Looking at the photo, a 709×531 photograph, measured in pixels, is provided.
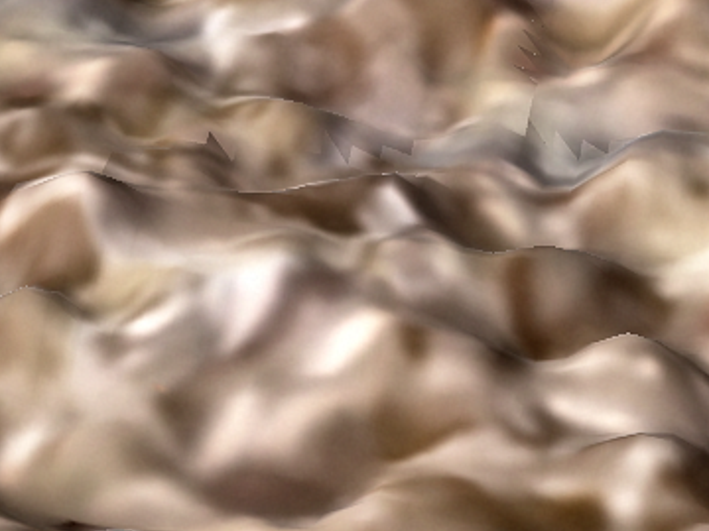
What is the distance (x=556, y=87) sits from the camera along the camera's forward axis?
0.53 metres

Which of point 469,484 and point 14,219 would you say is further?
point 14,219

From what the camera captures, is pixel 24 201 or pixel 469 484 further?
pixel 24 201

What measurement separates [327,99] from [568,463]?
0.260 feet

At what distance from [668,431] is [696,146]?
0.169ft

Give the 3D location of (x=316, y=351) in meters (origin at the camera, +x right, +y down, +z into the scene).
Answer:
(-0.004, 0.008, 0.476)

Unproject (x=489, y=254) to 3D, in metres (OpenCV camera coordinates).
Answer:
(0.014, -0.001, 0.490)

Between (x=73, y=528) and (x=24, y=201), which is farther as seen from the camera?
(x=24, y=201)

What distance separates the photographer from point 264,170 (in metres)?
0.51

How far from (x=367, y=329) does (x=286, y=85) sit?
0.06 m

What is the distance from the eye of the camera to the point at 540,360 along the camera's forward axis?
48.1 cm

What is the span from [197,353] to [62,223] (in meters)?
0.02

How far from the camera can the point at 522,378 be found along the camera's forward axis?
475 mm

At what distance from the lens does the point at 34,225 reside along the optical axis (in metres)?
0.49

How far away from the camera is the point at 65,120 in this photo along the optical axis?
51.2 cm

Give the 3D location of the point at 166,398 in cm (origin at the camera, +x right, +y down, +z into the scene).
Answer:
(-1.9, 1.3, 47.2)

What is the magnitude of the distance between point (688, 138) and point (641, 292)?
0.03m

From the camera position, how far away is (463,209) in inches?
19.83

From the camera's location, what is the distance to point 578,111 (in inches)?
20.56

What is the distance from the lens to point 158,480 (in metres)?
0.47

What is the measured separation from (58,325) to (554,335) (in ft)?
0.17
